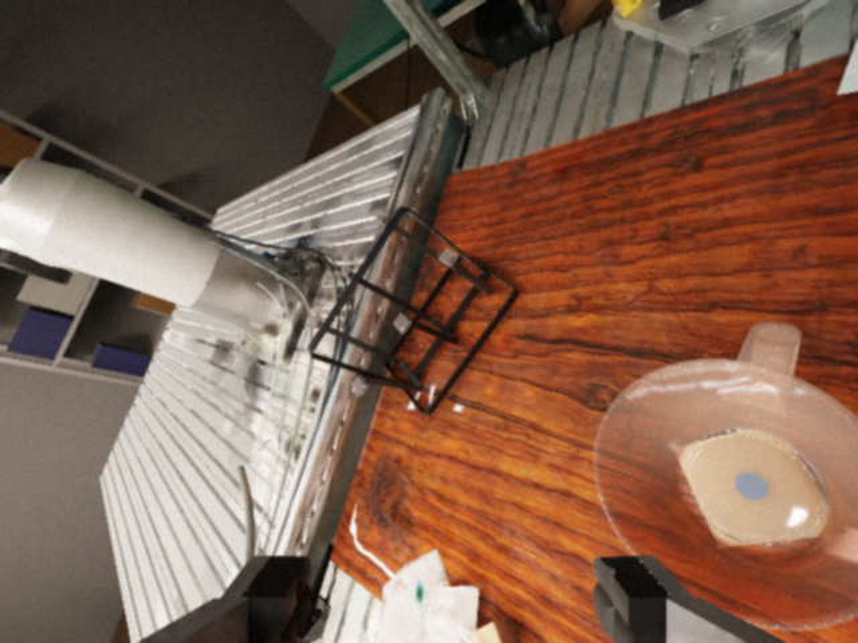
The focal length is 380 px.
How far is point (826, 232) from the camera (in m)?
0.289
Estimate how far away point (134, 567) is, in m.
0.804
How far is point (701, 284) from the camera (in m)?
0.333
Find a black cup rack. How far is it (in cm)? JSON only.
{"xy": [402, 323], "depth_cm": 36.2}
